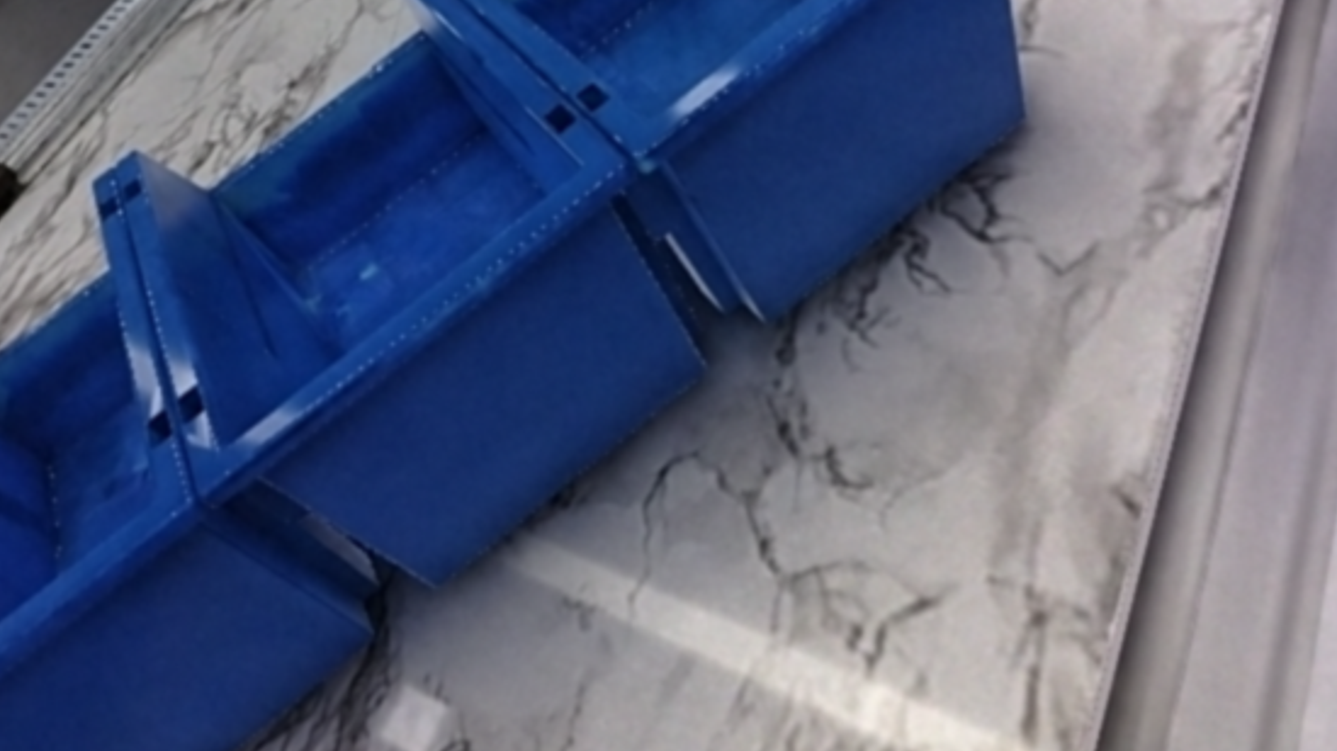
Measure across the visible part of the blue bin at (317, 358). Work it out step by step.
True size ~ 15.1 cm
Edges: (187, 447), (590, 124)
Size in the image = sqrt((590 - 187)**2 + (447 - 124)**2) = 516 px
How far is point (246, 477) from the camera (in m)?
0.284
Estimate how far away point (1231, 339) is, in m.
0.321
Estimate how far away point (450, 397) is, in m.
0.318
